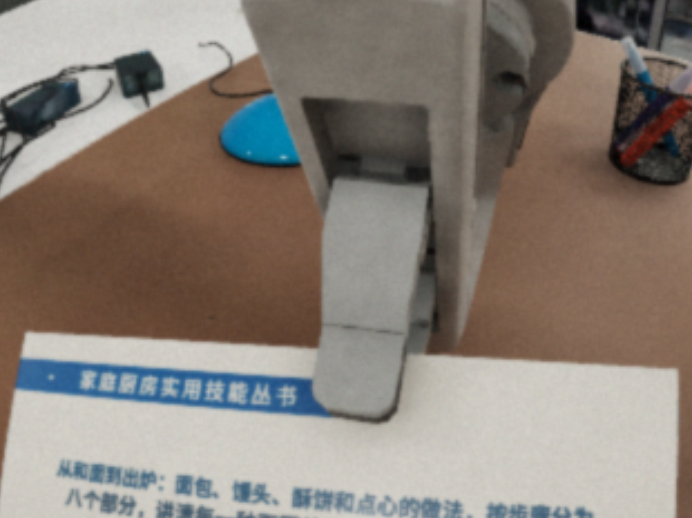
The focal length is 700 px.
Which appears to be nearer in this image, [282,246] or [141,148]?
[282,246]

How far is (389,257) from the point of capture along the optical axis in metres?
0.146

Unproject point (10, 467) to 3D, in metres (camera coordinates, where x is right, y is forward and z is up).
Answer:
(-0.090, 0.165, -0.053)

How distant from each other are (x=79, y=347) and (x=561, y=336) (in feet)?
1.122

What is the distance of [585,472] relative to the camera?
14.3cm

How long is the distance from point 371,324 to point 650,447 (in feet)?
0.225

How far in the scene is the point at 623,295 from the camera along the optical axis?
1.555 ft

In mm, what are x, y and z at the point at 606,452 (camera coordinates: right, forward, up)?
(58, 144, -42)

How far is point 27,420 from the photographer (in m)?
0.169

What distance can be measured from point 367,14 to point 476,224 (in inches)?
6.83

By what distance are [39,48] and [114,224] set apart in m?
0.631

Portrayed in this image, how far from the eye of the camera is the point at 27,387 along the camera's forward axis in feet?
0.566

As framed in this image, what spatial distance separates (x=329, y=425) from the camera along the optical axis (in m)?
0.156

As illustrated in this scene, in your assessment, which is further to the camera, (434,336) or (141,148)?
(141,148)

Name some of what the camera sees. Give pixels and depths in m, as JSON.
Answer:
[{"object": "black pen holder", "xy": [675, 173], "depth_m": 0.592}]

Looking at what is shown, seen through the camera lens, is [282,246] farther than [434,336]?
Yes

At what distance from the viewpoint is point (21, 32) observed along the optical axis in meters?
1.116

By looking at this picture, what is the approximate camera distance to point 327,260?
0.149 metres
